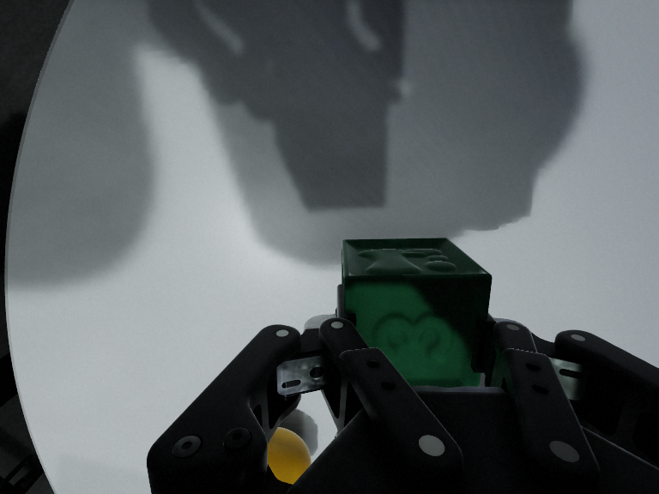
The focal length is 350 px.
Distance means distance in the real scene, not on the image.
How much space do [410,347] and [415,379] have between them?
0.01 metres

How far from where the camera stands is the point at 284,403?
11.6 centimetres

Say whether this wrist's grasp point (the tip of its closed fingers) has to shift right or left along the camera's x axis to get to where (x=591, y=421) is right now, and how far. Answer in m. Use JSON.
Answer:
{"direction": "right", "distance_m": 0.049}

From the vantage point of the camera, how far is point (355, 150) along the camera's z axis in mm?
234

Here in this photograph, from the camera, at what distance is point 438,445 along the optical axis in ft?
0.22

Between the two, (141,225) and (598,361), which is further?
(141,225)

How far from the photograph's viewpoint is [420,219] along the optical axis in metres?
0.25

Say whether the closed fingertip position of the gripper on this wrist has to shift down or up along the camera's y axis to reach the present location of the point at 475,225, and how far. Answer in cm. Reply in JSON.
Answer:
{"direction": "up", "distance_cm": 4.2}

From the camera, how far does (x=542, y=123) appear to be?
0.762 ft

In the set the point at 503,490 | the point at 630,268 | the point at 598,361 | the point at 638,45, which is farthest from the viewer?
the point at 630,268

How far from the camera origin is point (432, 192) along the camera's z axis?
0.24 meters

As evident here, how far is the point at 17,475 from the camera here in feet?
4.04

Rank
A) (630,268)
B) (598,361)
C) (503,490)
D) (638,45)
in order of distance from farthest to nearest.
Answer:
(630,268)
(638,45)
(598,361)
(503,490)

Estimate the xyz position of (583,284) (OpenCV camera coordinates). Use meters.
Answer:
(0.193, 0.028, 0.264)

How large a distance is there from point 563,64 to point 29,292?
40.2 centimetres

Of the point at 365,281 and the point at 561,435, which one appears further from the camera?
the point at 365,281

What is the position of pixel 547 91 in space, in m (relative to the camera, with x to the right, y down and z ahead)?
(0.142, -0.102, 0.227)

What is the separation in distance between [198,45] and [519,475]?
254mm

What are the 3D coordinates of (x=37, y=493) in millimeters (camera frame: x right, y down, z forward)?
(-1052, 888, 1253)

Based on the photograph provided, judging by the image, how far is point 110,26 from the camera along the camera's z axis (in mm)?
212

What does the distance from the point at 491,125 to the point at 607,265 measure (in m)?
0.14

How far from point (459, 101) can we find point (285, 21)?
121 millimetres

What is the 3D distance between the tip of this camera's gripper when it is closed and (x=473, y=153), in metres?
0.13

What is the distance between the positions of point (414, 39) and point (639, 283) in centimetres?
24.7

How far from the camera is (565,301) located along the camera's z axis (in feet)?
0.88

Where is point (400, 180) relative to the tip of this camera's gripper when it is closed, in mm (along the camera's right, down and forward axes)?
(15, -73, 71)

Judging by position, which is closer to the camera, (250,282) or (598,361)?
(598,361)
